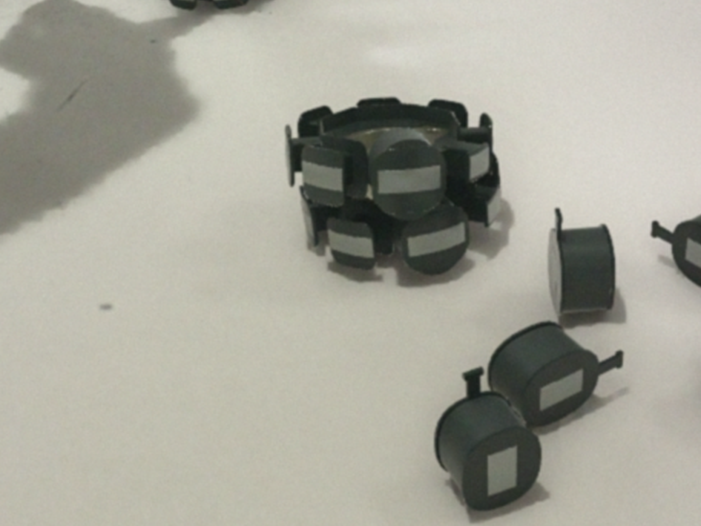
Now find how far the loose coil at 499,465 is from pixel 325,178. -> 143 millimeters
Which has the larger distance to the camera, pixel 417,169 or the loose coil at 499,465? -> pixel 417,169
Please report the distance between the lens and pixel 487,201. -> 503 millimeters
